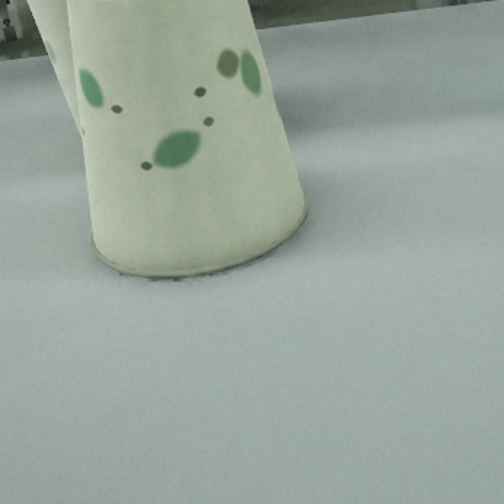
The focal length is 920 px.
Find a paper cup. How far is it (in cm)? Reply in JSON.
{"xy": [169, 63], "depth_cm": 25.8}
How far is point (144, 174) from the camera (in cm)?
26.9
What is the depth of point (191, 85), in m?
0.261
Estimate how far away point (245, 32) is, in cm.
27.2
